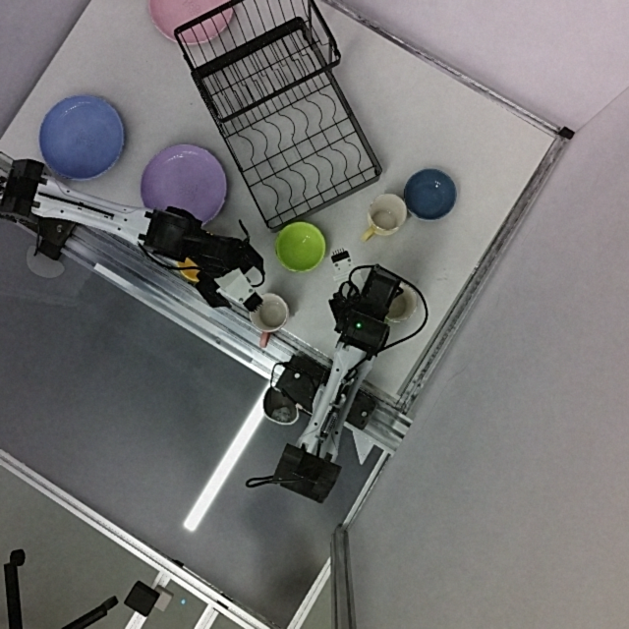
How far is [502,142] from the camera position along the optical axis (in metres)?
1.339

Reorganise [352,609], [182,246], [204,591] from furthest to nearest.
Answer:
[204,591] > [182,246] > [352,609]

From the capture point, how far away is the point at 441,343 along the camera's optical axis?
1345 millimetres

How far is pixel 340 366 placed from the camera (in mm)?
912

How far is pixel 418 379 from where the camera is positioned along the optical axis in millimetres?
1343

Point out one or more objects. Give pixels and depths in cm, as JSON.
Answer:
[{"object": "pink mug", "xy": [270, 320], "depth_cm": 132.5}, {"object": "dark blue bowl", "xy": [423, 193], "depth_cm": 133.0}, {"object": "lime green bowl", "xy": [302, 240], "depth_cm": 133.1}, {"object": "blue plate", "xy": [86, 140], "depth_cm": 136.0}, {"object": "yellow mug", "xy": [379, 216], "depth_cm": 133.1}]

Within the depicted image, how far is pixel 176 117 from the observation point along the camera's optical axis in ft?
4.465

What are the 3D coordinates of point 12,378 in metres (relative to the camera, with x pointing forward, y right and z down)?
(1.340, -0.698, 0.149)

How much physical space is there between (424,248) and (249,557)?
0.806 meters

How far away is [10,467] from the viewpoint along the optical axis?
1.326 meters

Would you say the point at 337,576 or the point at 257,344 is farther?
the point at 257,344

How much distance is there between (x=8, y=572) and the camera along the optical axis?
197.5cm

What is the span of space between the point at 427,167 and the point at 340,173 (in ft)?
0.656

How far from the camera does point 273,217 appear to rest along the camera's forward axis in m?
1.318

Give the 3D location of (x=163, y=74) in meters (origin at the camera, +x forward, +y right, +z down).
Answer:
(1.367, -0.356, -0.566)

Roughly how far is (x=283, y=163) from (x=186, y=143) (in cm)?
23.3

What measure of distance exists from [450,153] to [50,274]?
97.0cm

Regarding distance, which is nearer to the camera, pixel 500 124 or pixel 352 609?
pixel 352 609
